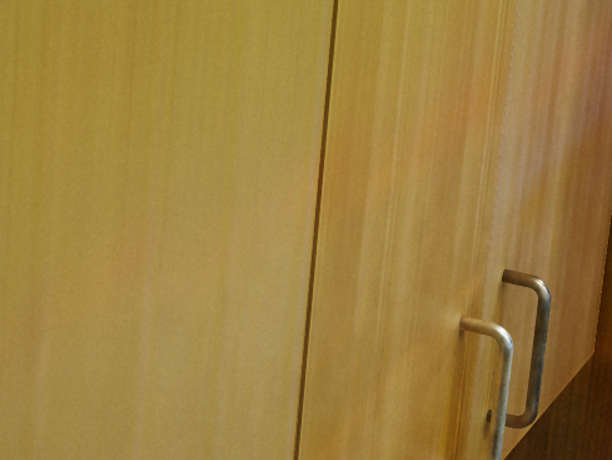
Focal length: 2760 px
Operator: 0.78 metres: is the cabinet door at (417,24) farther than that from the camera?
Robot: yes
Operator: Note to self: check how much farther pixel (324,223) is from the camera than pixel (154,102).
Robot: 0.23 metres
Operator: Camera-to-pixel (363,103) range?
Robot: 1.39 metres
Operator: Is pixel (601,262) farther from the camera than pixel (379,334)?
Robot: yes
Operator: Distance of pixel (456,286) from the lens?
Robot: 1.61 metres
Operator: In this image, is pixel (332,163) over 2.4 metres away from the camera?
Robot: no
